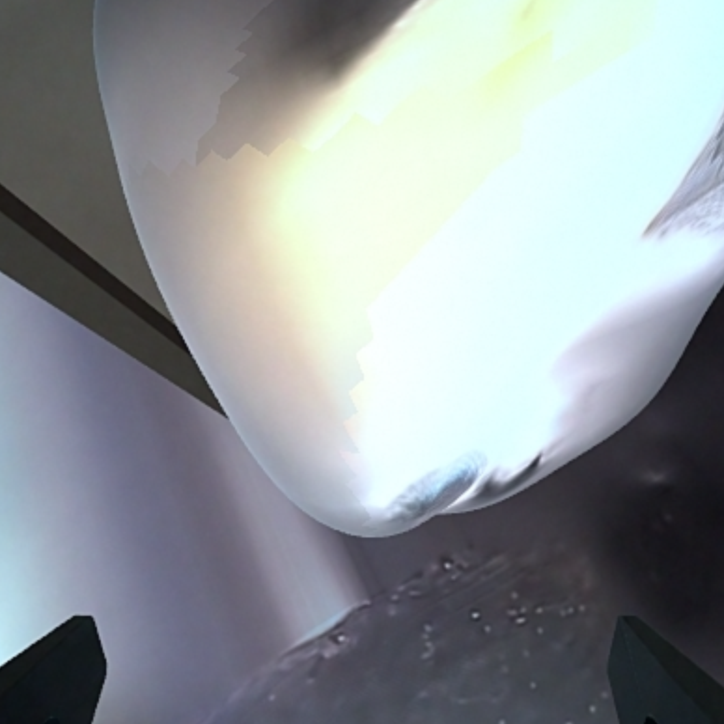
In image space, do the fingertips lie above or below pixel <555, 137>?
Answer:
The fingertips appear below pixel <555, 137> in the image.
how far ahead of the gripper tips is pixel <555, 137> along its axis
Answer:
Approximately 0.188 meters.
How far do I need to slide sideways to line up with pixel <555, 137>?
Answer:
Approximately 0.074 meters right.
